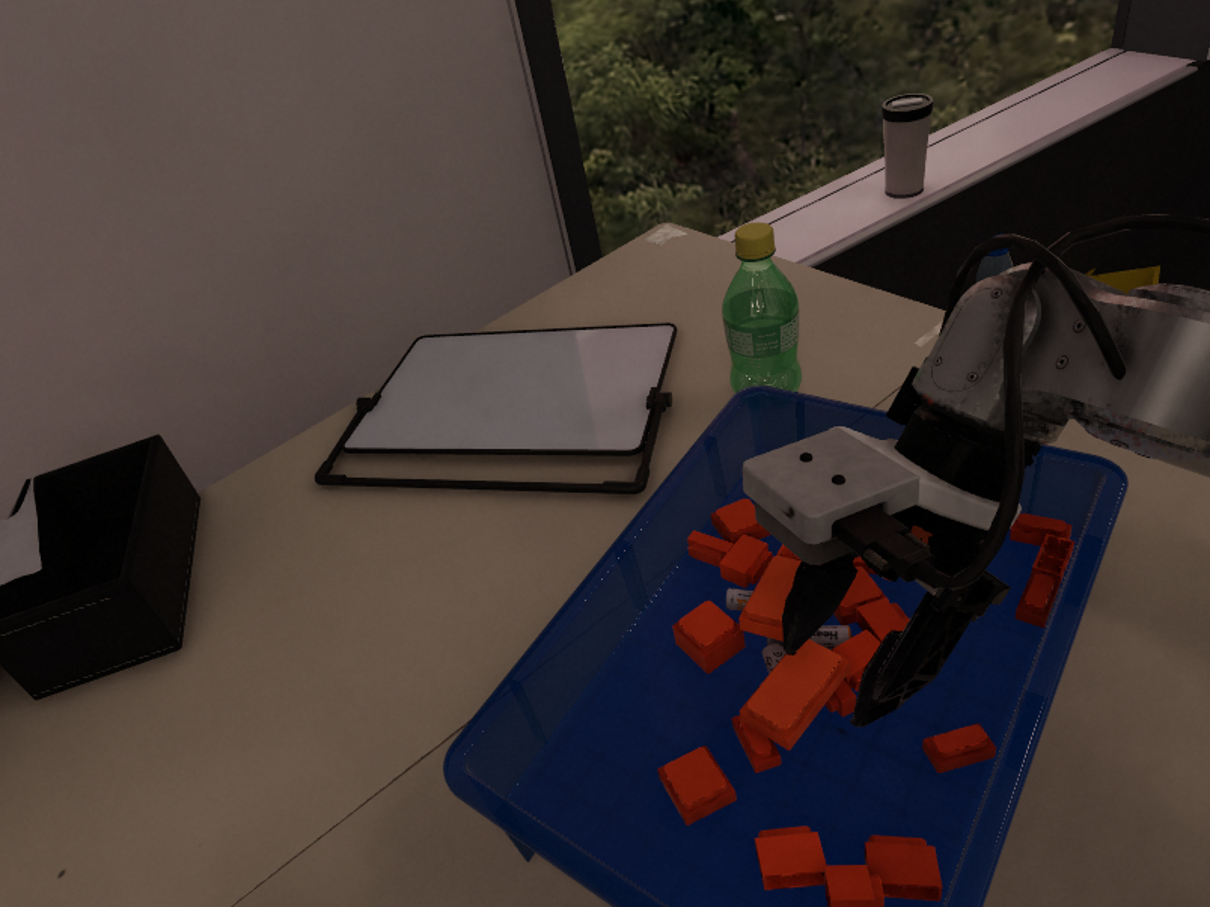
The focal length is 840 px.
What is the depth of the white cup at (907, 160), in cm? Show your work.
Actual size ≈ 18.5 cm
Edge pixels: (907, 93), (907, 197)
Size in pixels = 197 - 93 = 104 px
Depth = focal length * actual size / size in pixels = 840 * 18.5 / 104 = 149.4 cm
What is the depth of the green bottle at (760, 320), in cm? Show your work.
Actual size ≈ 5.7 cm
Edge pixels: (723, 322), (798, 318)
Size in pixels = sqrt((798 - 723)^2 + (322 - 318)^2) = 75 px
Depth = focal length * actual size / size in pixels = 840 * 5.7 / 75 = 63.8 cm
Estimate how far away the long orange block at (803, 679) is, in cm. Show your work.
Actual size ≈ 6.3 cm
Edge pixels: (762, 733), (827, 648)
Size in pixels = sqrt((827 - 762)^2 + (733 - 648)^2) = 107 px
Depth = focal length * actual size / size in pixels = 840 * 6.3 / 107 = 49.5 cm
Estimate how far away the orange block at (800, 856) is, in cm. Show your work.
Actual size ≈ 3.2 cm
Edge pixels: (758, 861), (824, 854)
Size in pixels = sqrt((824 - 758)^2 + (861 - 854)^2) = 66 px
Depth = focal length * actual size / size in pixels = 840 * 3.2 / 66 = 40.7 cm
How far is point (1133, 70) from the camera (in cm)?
176.6
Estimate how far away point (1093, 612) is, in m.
0.497
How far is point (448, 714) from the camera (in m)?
0.552
